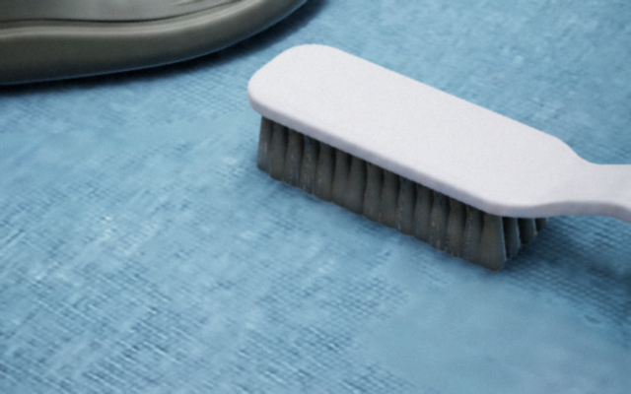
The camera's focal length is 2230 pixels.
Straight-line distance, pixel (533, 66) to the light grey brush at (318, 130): 109 millimeters.
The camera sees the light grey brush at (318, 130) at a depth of 650 millimeters.
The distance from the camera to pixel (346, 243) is 654 millimeters.
